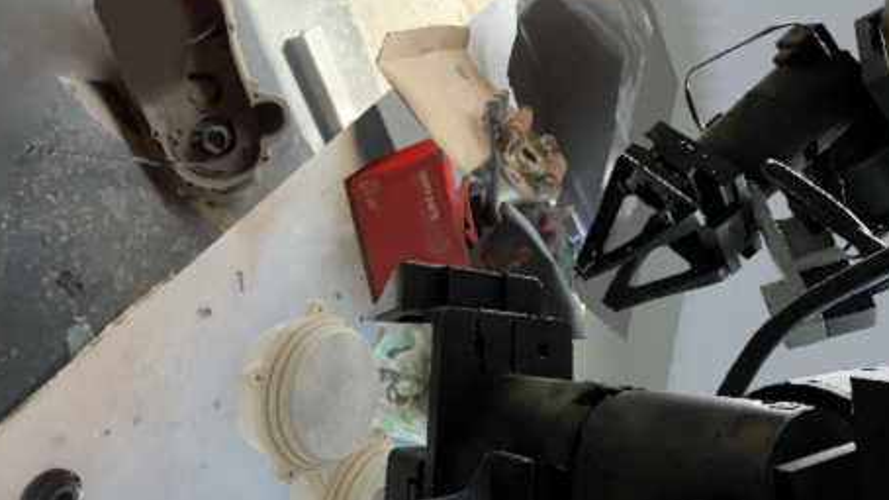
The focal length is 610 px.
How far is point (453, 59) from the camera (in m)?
0.60
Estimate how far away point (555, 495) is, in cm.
16.6
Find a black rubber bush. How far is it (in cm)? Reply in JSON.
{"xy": [44, 495], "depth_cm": 29.0}
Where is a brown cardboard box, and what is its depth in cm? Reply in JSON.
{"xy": [421, 81], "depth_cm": 53.6}
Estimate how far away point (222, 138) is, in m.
0.85
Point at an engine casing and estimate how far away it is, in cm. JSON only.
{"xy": [200, 73], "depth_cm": 83.5}
